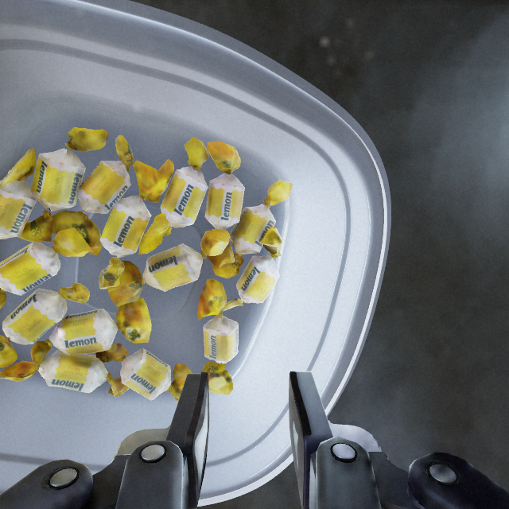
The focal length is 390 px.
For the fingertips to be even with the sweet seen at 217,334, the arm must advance 5.4 cm.
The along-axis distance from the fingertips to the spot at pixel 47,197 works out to 3.0 cm.
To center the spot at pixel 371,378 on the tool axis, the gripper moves 7.3 cm right and 4.8 cm down.
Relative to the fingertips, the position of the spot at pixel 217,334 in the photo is higher.
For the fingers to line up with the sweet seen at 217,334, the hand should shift 1.6 cm left.
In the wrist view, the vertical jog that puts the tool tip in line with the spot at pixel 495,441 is 11.8 cm down.
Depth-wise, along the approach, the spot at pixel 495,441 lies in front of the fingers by 13.3 cm.
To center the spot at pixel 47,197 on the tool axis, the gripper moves 7.7 cm left and 6.5 cm up.
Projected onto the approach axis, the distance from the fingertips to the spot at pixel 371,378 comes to 9.8 cm.
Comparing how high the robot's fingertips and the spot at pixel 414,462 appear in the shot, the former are higher.
